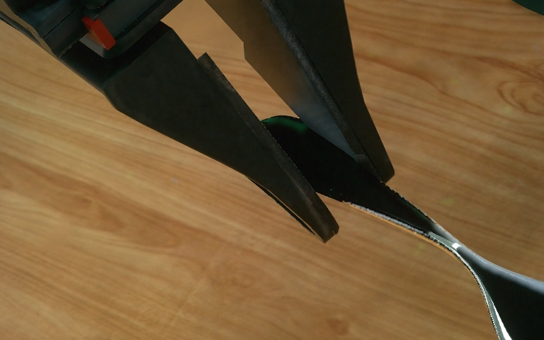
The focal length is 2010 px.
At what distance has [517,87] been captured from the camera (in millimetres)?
629

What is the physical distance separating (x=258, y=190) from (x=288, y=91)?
145mm

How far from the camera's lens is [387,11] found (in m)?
0.69

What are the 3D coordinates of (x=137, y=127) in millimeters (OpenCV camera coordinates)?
(-47, -15, 708)

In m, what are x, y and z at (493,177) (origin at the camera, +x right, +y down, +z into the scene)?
(0.067, 0.002, 0.606)

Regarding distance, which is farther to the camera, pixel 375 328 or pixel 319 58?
pixel 375 328

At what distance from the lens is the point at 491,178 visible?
606mm

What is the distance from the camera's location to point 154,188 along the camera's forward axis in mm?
680

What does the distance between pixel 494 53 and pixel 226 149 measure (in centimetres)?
18.5

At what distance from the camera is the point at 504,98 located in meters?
0.63

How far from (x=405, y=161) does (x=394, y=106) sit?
0.091 ft

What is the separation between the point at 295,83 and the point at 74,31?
0.07 metres

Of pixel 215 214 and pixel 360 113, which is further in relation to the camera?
pixel 215 214

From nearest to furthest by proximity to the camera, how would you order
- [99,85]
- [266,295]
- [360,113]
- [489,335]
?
[99,85], [360,113], [489,335], [266,295]

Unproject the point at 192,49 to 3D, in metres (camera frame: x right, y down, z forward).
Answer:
(-0.029, -0.044, 0.725)

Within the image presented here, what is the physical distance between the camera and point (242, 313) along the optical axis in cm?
61.7

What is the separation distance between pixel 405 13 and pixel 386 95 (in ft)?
0.13

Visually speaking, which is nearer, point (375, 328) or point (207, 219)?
point (375, 328)

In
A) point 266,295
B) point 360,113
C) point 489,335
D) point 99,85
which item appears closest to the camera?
point 99,85

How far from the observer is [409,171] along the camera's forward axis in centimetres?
62.6

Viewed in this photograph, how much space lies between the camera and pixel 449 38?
0.66 m

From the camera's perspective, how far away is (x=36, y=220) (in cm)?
69.9

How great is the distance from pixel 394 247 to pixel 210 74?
149 millimetres
